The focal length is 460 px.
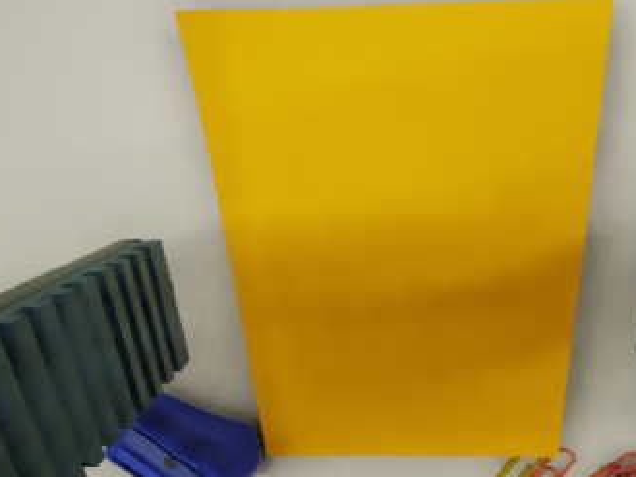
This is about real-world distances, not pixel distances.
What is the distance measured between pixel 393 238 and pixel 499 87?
3.5 centimetres

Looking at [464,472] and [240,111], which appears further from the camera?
[464,472]

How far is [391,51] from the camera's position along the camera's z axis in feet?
0.284

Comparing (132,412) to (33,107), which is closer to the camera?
(132,412)

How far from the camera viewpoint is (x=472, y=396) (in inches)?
4.02

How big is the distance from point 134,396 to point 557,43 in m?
0.093

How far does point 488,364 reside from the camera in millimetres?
99

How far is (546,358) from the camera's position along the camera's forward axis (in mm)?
95

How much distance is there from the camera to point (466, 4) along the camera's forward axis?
81 millimetres

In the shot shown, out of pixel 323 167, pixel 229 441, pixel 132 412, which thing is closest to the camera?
pixel 132 412

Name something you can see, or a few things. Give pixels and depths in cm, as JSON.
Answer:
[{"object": "blue pencil sharpener", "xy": [173, 456], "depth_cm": 11.3}]

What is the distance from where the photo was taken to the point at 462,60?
0.275ft

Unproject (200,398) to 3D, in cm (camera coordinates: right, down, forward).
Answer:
(-2.9, 4.3, 12.5)

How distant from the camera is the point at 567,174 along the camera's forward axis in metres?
0.084

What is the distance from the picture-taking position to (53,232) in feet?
0.389

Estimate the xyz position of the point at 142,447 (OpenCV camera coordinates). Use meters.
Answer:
(-0.041, 0.052, 0.118)

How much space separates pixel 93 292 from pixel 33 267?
2.47 inches

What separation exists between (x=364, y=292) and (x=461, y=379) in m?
0.031
